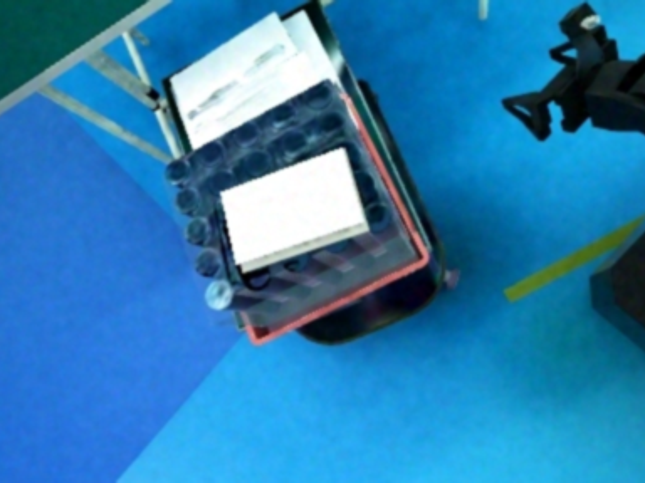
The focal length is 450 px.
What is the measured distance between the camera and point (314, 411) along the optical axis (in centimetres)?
141.3

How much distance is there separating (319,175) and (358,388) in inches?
33.55

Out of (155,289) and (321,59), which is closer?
(321,59)

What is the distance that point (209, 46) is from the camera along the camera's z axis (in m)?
1.81

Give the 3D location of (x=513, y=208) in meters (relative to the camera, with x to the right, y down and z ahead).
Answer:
(0.584, -0.100, 1.344)

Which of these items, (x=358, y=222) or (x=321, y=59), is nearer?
(x=358, y=222)

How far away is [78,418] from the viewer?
166.3 centimetres

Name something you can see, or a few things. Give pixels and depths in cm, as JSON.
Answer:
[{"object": "red tray", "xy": [262, 332], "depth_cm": 95.0}, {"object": "white rectangular sheet", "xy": [249, 57], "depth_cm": 102.6}, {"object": "white rectangular slab", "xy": [325, 242], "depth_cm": 73.4}]

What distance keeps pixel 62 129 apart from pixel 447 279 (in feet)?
5.44

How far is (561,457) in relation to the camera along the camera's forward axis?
3.873 feet

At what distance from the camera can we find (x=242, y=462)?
145.4cm

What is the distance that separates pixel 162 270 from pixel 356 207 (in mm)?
1150

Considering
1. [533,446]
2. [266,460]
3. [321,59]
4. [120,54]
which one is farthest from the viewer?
[120,54]

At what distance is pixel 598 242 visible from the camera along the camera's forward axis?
125.0cm

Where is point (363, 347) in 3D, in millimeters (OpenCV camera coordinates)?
(130, 331, 1404)

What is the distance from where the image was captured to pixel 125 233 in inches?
69.15

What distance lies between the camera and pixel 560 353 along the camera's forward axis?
1229 mm

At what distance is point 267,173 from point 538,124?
0.44 metres
